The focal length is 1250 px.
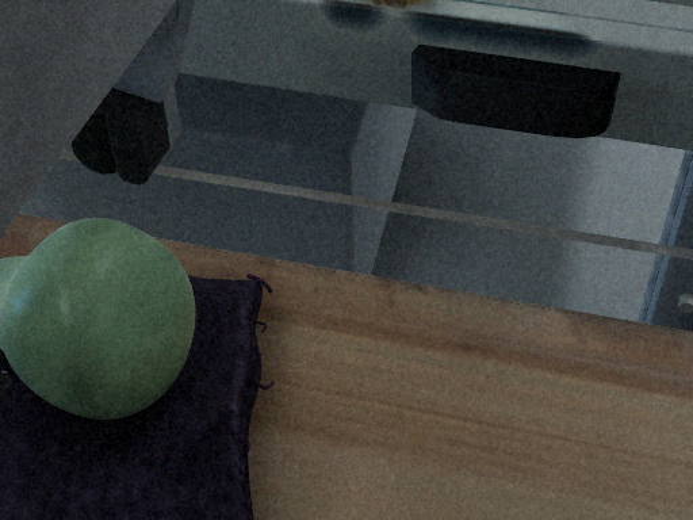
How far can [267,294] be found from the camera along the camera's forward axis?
299 mm

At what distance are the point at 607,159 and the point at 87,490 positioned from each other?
55.9 cm

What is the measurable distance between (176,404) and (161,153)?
0.05 metres

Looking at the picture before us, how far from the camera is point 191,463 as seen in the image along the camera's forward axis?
254 mm

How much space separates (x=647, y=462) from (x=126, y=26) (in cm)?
14.6

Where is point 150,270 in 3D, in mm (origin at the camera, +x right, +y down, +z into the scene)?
(-38, 2, 243)

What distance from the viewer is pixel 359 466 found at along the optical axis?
271 mm

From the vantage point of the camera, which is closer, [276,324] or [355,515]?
[355,515]

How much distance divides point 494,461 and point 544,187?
0.49 m

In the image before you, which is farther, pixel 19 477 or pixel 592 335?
pixel 592 335

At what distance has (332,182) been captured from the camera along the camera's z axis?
1.917 ft

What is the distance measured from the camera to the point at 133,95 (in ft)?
0.82

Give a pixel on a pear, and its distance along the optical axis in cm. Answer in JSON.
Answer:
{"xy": [68, 314], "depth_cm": 23.4}

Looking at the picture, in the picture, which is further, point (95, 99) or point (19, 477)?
point (19, 477)

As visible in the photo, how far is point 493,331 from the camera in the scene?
0.29 meters

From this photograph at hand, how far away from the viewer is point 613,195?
740 mm

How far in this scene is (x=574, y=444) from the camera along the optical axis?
0.895 ft

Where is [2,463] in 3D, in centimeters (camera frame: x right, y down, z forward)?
(-7.1, 4.2, 25.6)
